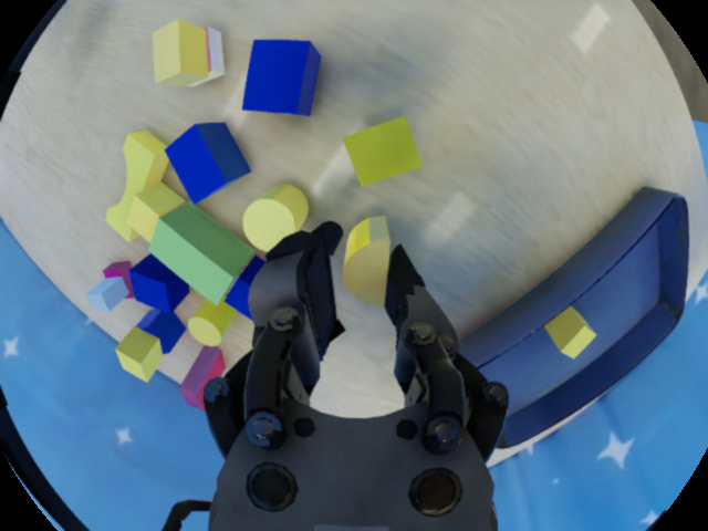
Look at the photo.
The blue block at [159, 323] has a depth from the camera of 18.9 cm.
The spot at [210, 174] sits 11.9 cm from the camera.
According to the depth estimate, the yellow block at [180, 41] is 7.8 cm from the camera.
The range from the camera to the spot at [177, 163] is 11.6 cm.
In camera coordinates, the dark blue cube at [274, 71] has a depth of 9.7 cm.
